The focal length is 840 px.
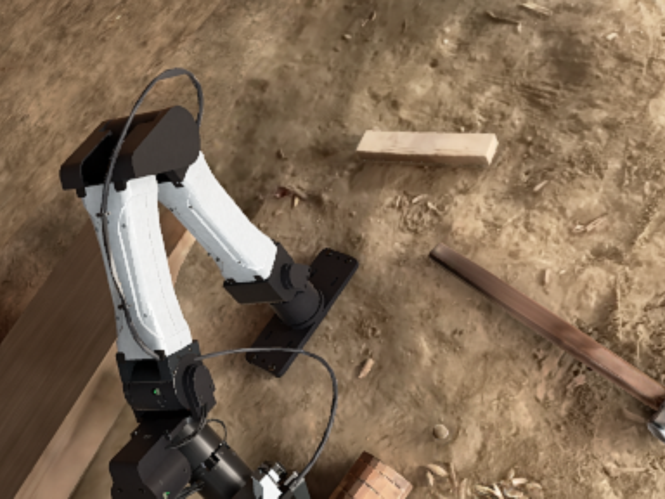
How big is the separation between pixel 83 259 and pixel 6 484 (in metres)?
0.37

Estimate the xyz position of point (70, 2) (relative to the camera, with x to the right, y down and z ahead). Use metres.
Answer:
(-0.651, -0.612, 2.094)

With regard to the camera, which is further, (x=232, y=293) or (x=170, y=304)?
(x=232, y=293)

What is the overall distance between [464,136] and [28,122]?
1.05 meters

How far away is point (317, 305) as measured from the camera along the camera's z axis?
114.0 cm

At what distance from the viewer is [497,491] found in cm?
90.2

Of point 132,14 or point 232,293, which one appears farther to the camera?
point 132,14

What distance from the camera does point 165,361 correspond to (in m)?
0.83

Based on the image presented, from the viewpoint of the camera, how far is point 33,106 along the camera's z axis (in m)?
1.85

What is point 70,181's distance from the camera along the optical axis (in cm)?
82.7

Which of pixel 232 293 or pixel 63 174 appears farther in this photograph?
pixel 232 293

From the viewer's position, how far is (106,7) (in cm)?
199.5

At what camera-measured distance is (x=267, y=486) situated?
81.8 centimetres

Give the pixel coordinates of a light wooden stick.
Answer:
(485, 144)

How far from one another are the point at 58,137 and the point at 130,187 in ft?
3.30

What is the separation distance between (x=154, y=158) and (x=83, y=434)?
0.50 m

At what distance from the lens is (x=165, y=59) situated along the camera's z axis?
1.74 meters

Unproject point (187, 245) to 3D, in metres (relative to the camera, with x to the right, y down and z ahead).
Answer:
(-0.217, -0.006, 1.265)
